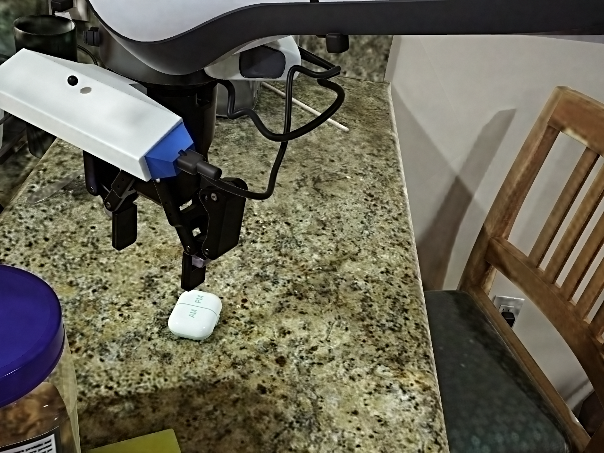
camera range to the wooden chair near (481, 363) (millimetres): 1166
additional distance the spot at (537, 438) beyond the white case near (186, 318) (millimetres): 415
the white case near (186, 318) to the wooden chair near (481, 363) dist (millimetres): 670
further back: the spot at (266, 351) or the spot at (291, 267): spot at (291, 267)
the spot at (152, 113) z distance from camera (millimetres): 387
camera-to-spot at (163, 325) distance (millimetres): 681
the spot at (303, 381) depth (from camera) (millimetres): 645
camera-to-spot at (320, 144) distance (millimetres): 1043
